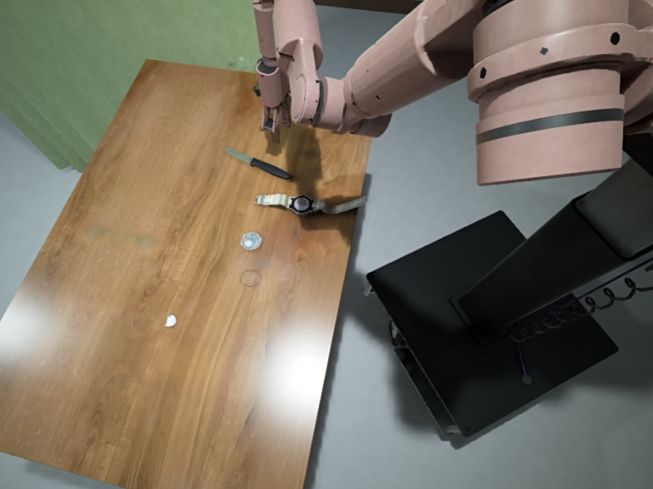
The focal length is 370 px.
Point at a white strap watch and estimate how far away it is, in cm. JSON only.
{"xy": [298, 208], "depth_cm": 85.0}
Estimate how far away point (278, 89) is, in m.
0.74
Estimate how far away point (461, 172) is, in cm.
177.8
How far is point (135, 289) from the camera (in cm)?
80.3
